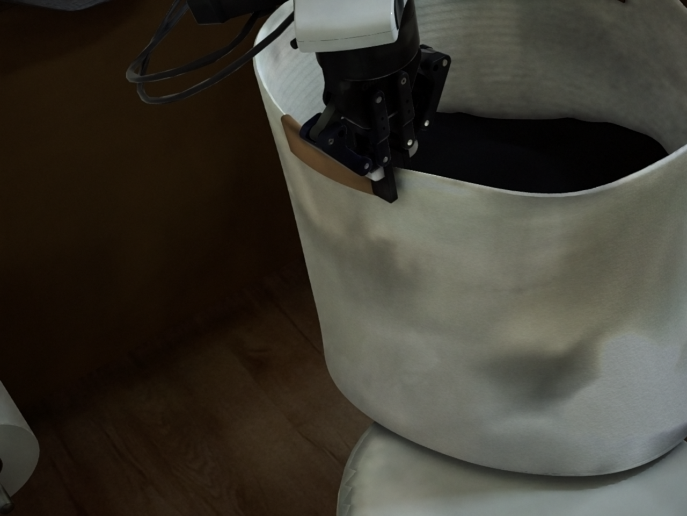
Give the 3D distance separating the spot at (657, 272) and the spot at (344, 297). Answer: 0.28 metres
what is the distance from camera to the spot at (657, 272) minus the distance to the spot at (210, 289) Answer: -0.74 metres
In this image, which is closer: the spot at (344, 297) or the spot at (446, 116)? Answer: The spot at (344, 297)
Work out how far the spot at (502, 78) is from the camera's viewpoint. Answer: 1.29 metres
